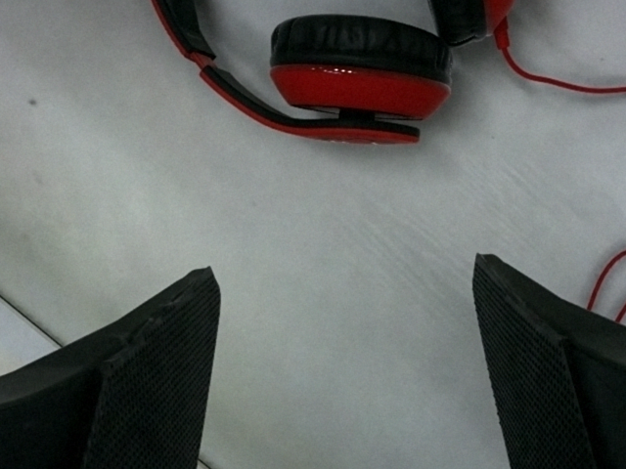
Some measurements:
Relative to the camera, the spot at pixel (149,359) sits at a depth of 10.9 cm.
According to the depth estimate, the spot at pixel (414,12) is 35.1 cm from the camera.
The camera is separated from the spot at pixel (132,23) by 38.3 cm.
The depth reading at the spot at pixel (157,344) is 11.3 cm.
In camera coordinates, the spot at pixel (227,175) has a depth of 39.0 cm.
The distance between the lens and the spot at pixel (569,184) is 35.2 cm.
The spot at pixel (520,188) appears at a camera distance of 35.8 cm.
